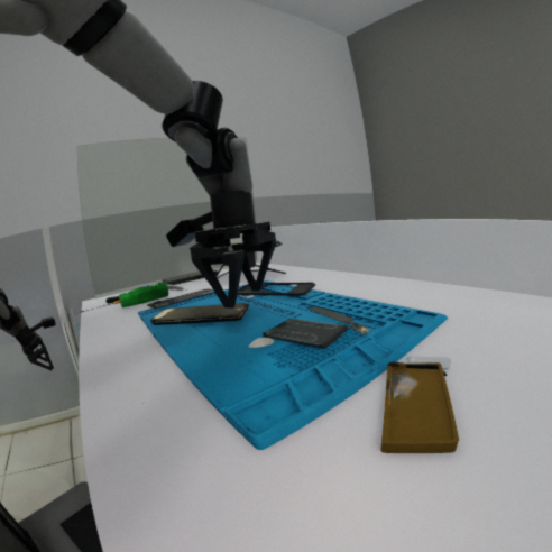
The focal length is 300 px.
distance from camera to the blue repair mat near (222, 359)? -> 31 centimeters
Estimate depth: the brownish-gold container near (423, 420). -> 17 centimeters
Find which of the grey phone screen near (173, 315) and the grey phone battery near (328, 332) lies farther from the camera. -> the grey phone screen
How far does the point at (233, 316) lie from the point of view of this shot? -> 44 centimeters
Roughly how far is the grey phone battery near (328, 332) from the grey phone screen near (173, 315) in the actual scene? -> 27 centimeters
